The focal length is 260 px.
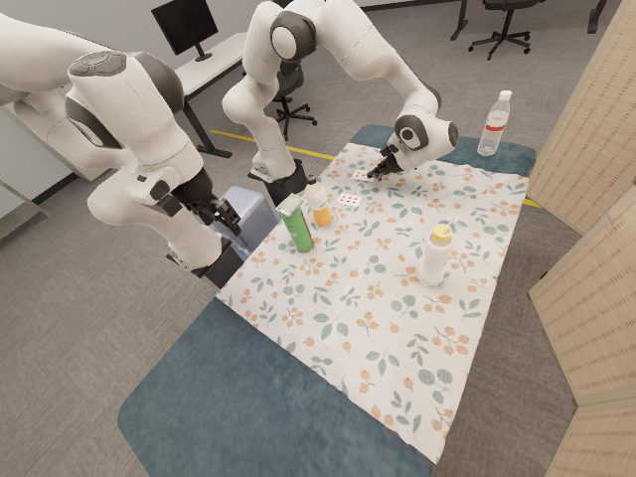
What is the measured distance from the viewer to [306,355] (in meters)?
0.68

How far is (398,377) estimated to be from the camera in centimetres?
60.4

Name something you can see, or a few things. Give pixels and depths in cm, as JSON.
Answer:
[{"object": "clear water bottle", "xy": [490, 136], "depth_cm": 91.5}, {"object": "green can", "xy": [294, 230], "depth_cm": 78.5}, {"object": "orange white drink bottle", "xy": [323, 217], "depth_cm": 89.4}]

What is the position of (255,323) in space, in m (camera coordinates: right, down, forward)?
(-0.184, 0.251, 0.763)

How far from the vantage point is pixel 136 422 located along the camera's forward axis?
0.67m

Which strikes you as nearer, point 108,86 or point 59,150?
point 108,86

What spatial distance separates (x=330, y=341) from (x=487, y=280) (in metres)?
0.45

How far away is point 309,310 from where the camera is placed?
75.2cm

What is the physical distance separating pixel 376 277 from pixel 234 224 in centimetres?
45.2

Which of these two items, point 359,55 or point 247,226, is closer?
point 359,55

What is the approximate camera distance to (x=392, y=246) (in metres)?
0.82

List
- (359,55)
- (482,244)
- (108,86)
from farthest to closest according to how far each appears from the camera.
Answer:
(482,244) > (359,55) > (108,86)

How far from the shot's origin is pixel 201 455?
0.59 meters

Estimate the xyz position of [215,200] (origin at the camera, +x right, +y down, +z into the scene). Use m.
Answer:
(-0.196, -0.073, 0.491)

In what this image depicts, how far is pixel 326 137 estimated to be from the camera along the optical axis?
267.4 cm

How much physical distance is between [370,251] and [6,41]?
0.86 metres

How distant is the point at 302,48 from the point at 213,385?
88.6 cm

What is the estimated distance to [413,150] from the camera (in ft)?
2.51
